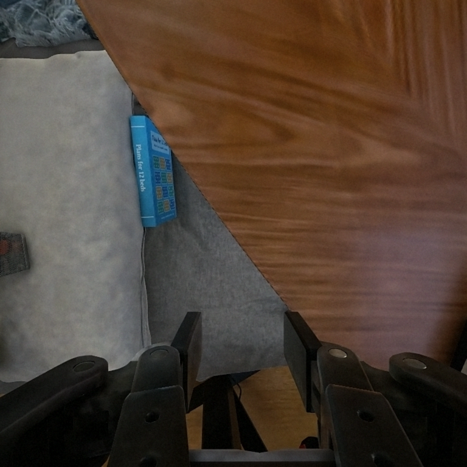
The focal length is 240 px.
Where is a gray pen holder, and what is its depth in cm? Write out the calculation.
Location: (19, 249)
Edge pixels: (15, 233), (15, 273)
Apparent span = 273 - 233 = 40 px
True span: about 7.1 cm
Depth = focal length * true span / apparent span = 240 * 7.1 / 40 = 42.6 cm
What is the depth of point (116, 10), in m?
0.179
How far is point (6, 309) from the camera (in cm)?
45.9
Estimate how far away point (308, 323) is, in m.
0.197
